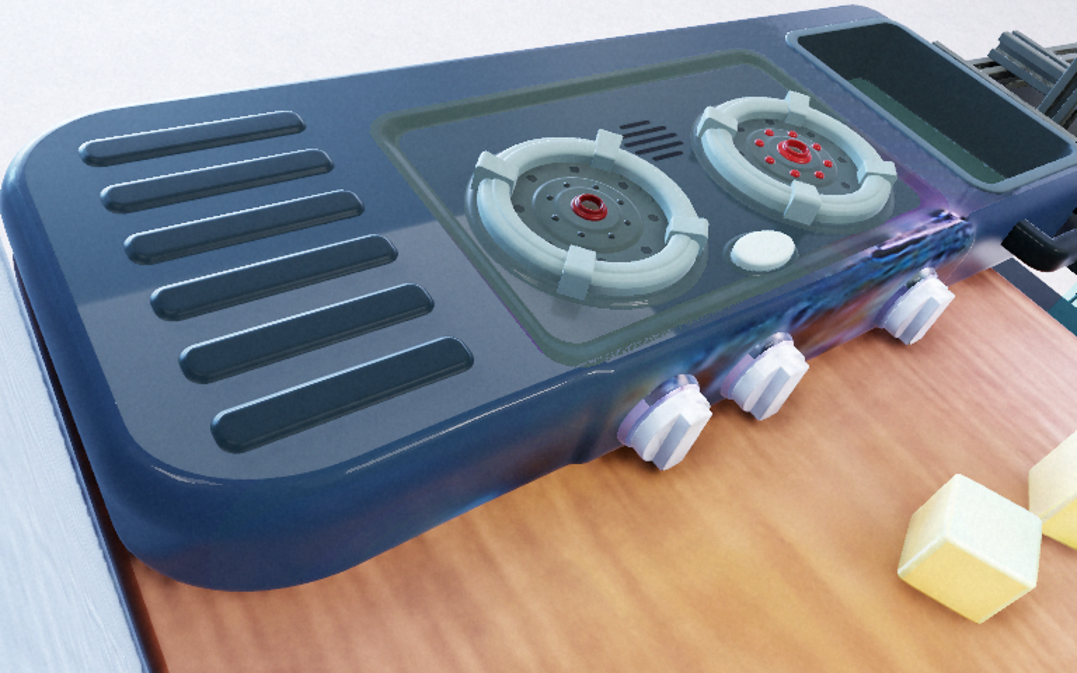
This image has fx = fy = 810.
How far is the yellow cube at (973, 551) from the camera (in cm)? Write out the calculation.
Actual span: about 4.4 cm
Edge pixels: (911, 517), (1035, 585)
Span in pixels = sqrt((1035 - 911)^2 + (585 - 517)^2) = 141 px
Distance from the camera = focal length * actual span / span in pixels = 810 * 4.4 / 141 = 25.3 cm
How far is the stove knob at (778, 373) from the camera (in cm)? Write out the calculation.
Actual span: about 2.8 cm
Edge pixels: (743, 410), (799, 353)
Span in pixels = sqrt((799 - 743)^2 + (410 - 353)^2) = 80 px
Distance from the camera = focal length * actual span / span in pixels = 810 * 2.8 / 80 = 28.4 cm
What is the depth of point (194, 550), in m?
0.20
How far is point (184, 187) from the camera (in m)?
0.25
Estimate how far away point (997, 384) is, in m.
0.34
